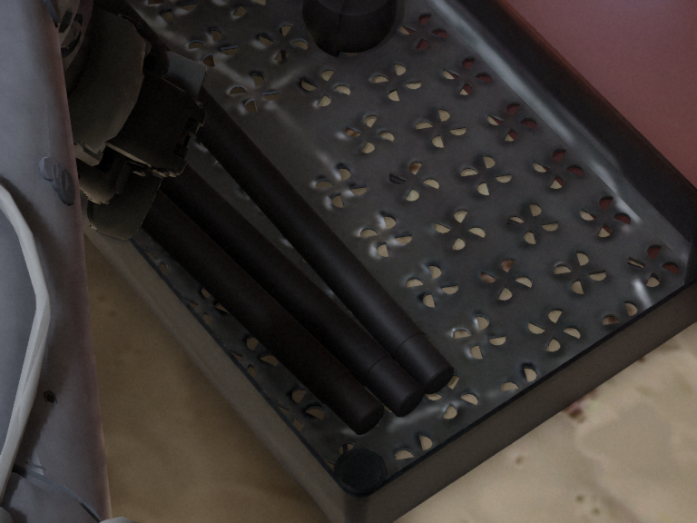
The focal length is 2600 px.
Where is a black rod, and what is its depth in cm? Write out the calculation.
Location: (247, 168)
Opposite edges: (301, 256), (331, 229)
Size in pixels = sqrt((331 - 301)^2 + (256 - 229)^2) = 40 px
Physical size ≈ 1.4 cm
Distance from the camera = focal length * physical size / size in pixels = 2600 * 1.4 / 40 = 91.0 cm
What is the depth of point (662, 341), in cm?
88.0
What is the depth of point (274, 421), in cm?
82.9
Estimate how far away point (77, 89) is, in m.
0.718
